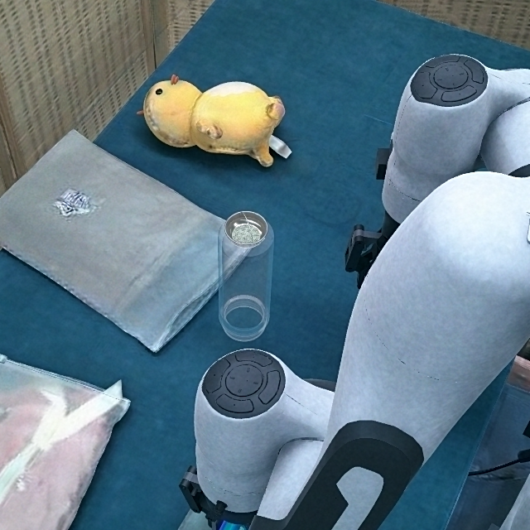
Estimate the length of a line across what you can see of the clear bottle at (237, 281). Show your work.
Actual size ≈ 6.5 cm
Edge pixels: (218, 281), (271, 281)
Size in pixels = 271 - 218 = 53 px
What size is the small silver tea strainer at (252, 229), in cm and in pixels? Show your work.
Actual size ≈ 5.1 cm
Edge pixels: (224, 229), (268, 229)
Size in pixels = 268 - 224 = 44 px
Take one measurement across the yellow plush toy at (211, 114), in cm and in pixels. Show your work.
Actual size ≈ 19.7 cm
Edge pixels: (145, 100), (273, 128)
Size in pixels = √((273 - 145)² + (128 - 100)²) = 131 px
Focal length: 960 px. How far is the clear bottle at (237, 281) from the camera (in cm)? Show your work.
Depth = focal length · actual size / size in pixels = 960 · 6.5 / 53 = 117.7 cm
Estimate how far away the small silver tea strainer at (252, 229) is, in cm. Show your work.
Depth = focal length · actual size / size in pixels = 960 · 5.1 / 44 = 111.3 cm
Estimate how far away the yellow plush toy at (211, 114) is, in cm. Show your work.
Depth = focal length · actual size / size in pixels = 960 · 19.7 / 131 = 144.4 cm
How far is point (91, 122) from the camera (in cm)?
208.5
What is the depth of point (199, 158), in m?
1.464
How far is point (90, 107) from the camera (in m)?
2.056
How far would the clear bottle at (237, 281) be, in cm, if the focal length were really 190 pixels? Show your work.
Depth = focal length · actual size / size in pixels = 190 · 6.5 / 53 = 23.3 cm
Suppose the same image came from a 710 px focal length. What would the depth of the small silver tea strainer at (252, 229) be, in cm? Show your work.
Depth = focal length · actual size / size in pixels = 710 · 5.1 / 44 = 82.3 cm
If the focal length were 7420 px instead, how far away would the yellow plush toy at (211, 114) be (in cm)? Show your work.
Depth = focal length · actual size / size in pixels = 7420 · 19.7 / 131 = 1115.8 cm
